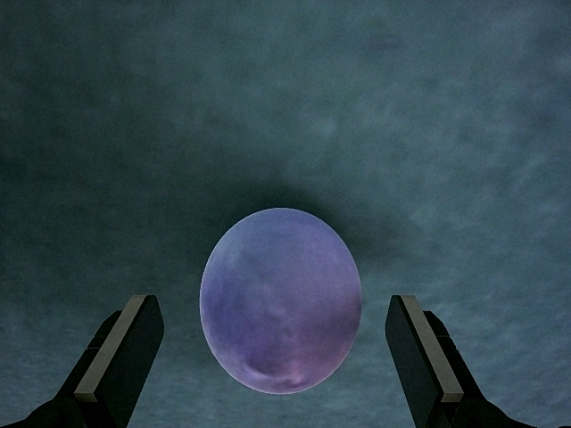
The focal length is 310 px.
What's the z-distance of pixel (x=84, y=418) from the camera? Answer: About 0.076 metres
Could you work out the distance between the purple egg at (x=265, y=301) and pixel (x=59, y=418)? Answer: About 0.054 metres
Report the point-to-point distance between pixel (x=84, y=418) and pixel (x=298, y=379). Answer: About 0.056 metres
